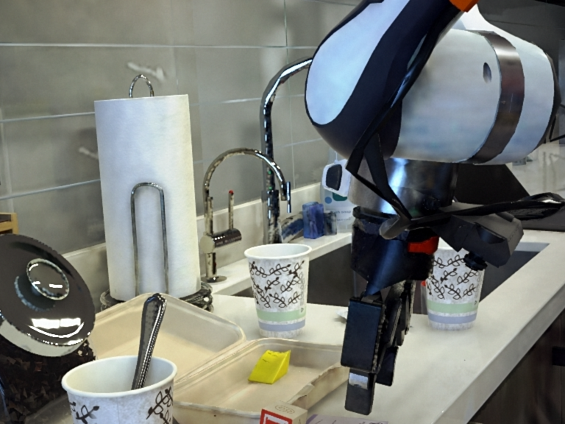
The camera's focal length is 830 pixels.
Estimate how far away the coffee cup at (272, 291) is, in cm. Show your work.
True size ~ 7.1 cm
Endpoints: (253, 291), (307, 291)
Size in pixels = 307 - 253 = 54 px
Depth = focal length * true size / size in pixels = 830 * 7.1 / 54 = 109.1 cm
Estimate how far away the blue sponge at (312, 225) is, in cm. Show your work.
True size ~ 8.1 cm
Endpoints: (312, 201), (313, 239)
Size in pixels = sqrt((313 - 312)**2 + (239 - 201)**2) = 38 px
Depth = focal length * true size / size in pixels = 830 * 8.1 / 38 = 176.9 cm
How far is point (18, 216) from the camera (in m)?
1.158
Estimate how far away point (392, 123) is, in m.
0.548
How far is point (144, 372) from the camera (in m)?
0.672
